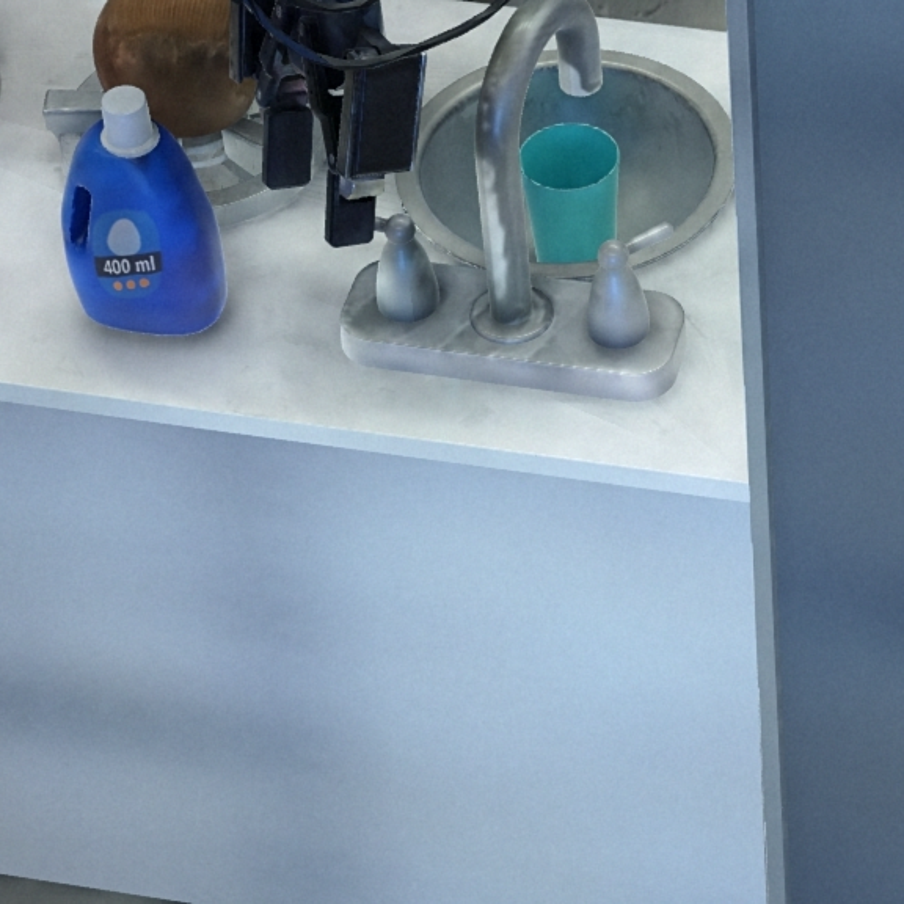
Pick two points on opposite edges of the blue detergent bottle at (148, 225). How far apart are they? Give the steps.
Actual size ≈ 7.0 cm
Edges: (63, 236), (216, 217)
Size in the image = √((216 - 63)² + (236 - 217)²) = 154 px
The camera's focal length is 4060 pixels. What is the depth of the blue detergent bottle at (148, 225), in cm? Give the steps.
Distance = focal length × actual size / size in the image = 4060 × 7.0 / 154 = 184.5 cm
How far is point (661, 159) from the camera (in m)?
1.997
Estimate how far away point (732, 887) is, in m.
2.021
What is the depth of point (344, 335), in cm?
185.1
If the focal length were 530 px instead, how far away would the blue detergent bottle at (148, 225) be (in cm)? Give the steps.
Distance = focal length × actual size / size in the image = 530 × 7.0 / 154 = 24.1 cm
